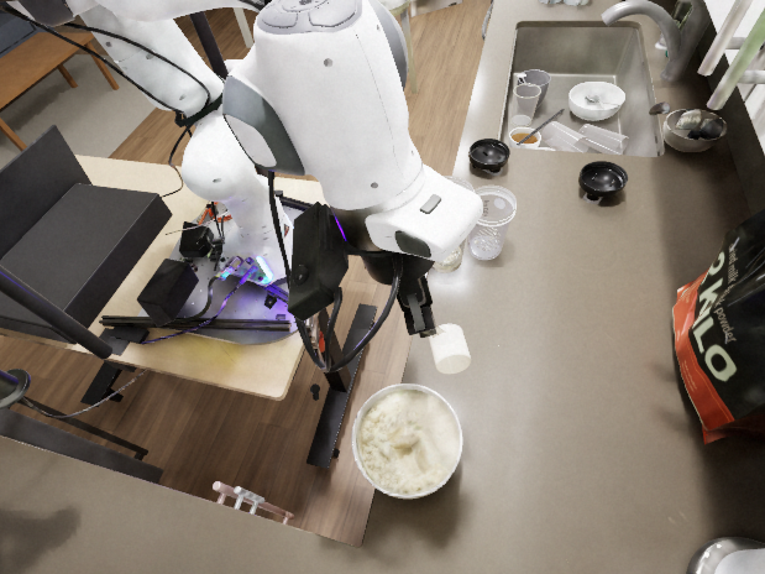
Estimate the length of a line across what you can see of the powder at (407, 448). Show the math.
Actual size ≈ 15.2 cm
Edges: (407, 389), (407, 494)
Size in pixels = 494 − 389 = 105 px
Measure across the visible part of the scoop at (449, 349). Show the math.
Actual size ≈ 6.4 cm
Edges: (442, 324), (456, 373)
Size in pixels = √((456 − 442)² + (373 − 324)²) = 51 px
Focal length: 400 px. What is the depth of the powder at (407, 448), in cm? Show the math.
Depth = focal length × actual size / size in pixels = 400 × 15.2 / 105 = 57.9 cm
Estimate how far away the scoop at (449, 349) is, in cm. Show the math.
Depth = focal length × actual size / size in pixels = 400 × 6.4 / 51 = 50.2 cm
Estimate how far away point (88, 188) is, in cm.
120.8
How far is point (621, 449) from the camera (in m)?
0.618
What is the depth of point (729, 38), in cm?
35.2
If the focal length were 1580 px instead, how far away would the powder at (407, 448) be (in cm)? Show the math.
Depth = focal length × actual size / size in pixels = 1580 × 15.2 / 105 = 228.7 cm
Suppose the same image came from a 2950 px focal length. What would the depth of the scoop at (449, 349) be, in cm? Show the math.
Depth = focal length × actual size / size in pixels = 2950 × 6.4 / 51 = 370.2 cm
